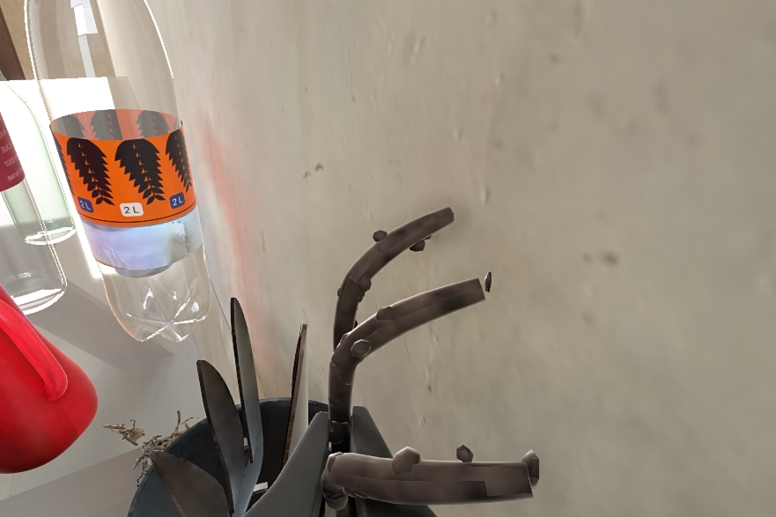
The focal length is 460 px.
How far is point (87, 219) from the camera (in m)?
0.396
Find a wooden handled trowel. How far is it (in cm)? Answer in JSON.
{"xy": [298, 429], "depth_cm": 12.8}
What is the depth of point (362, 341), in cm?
8.5
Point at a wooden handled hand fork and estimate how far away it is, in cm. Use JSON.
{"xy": [440, 481], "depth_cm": 6.0}
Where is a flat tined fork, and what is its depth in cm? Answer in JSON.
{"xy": [196, 503], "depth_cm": 13.5}
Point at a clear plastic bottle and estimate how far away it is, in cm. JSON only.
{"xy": [107, 64], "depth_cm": 32.7}
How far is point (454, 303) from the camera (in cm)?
8.1
